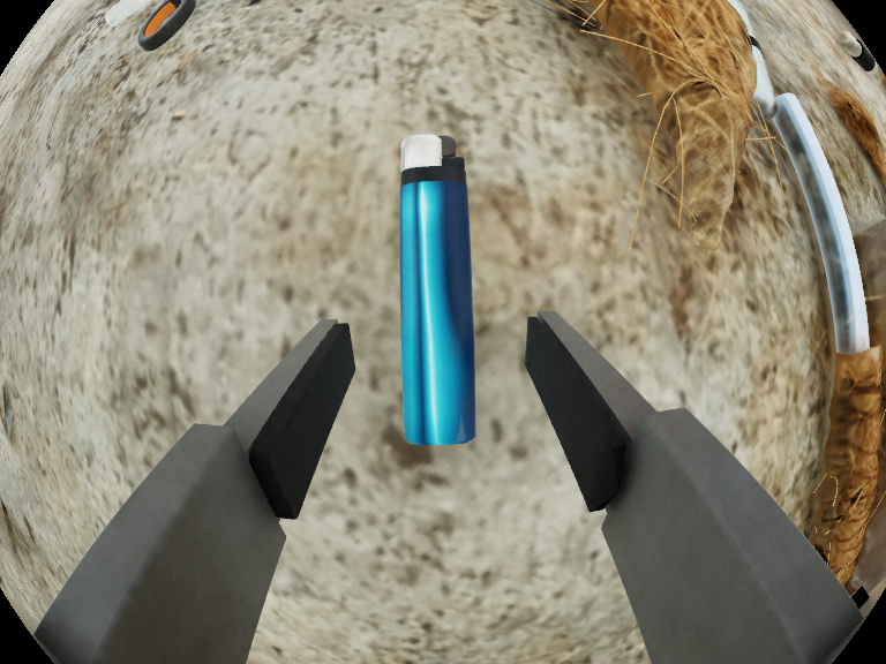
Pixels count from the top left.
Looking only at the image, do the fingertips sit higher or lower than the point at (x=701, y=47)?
lower
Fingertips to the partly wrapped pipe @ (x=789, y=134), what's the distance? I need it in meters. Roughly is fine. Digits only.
0.18
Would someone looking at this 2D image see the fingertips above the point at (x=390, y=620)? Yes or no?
yes
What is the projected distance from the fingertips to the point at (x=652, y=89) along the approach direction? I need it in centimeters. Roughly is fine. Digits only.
3
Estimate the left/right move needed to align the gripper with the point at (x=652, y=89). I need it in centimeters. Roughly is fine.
right by 7
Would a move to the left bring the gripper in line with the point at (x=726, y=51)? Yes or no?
no
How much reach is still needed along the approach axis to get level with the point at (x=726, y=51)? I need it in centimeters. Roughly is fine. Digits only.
2
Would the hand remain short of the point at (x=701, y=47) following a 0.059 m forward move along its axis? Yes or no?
no
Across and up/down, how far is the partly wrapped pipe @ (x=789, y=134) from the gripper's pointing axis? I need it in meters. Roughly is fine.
right by 0.16 / up by 0.08
